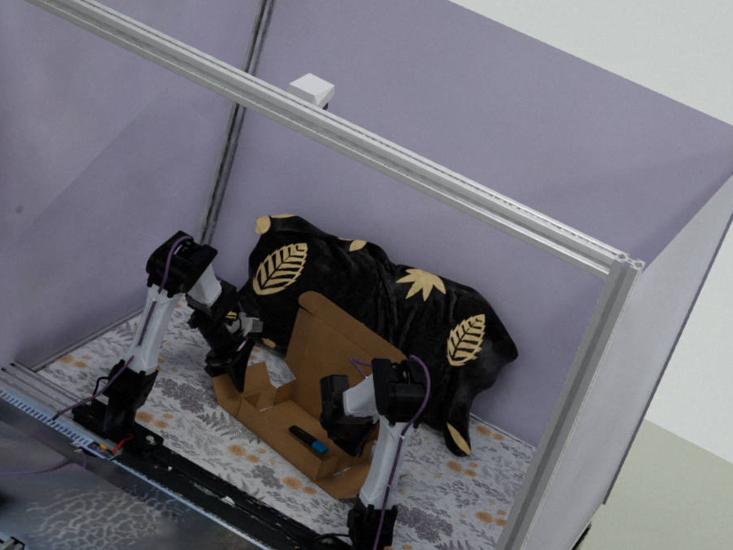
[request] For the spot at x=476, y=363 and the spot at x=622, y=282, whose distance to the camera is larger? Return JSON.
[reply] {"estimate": "spot at x=476, y=363"}
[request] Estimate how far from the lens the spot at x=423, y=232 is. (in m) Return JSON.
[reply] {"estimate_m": 3.48}
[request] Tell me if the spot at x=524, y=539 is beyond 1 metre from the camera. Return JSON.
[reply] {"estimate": true}
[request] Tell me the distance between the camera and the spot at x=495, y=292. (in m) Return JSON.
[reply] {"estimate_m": 3.44}
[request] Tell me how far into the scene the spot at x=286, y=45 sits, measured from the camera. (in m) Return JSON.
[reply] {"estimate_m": 3.49}
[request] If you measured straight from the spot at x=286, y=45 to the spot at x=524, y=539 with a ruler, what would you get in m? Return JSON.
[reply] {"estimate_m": 1.61}
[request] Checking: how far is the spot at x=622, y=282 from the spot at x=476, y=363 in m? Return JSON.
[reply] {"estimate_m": 1.26}
